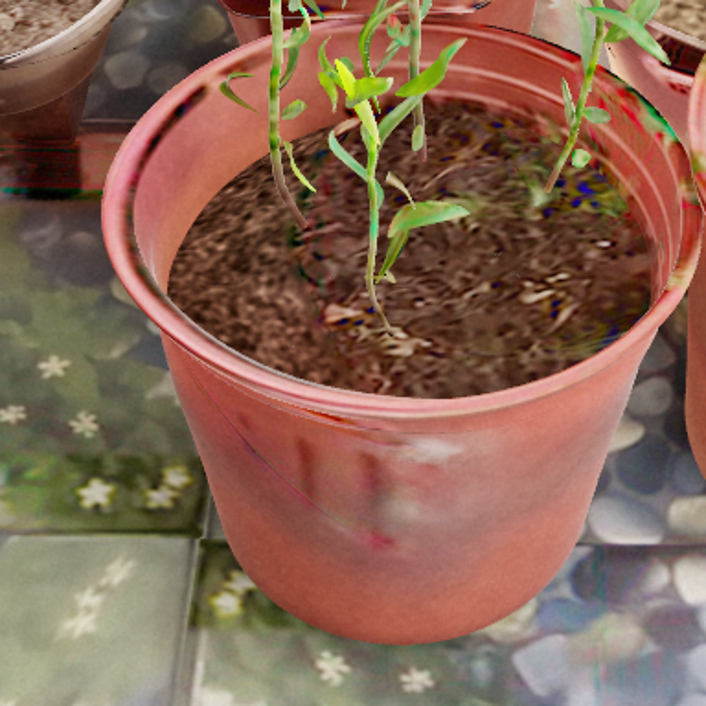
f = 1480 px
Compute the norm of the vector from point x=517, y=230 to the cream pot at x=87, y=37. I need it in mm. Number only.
413

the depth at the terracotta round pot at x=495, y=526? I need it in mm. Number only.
846

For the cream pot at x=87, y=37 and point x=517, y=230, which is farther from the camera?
cream pot at x=87, y=37

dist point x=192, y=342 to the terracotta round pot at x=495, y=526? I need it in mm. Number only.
214

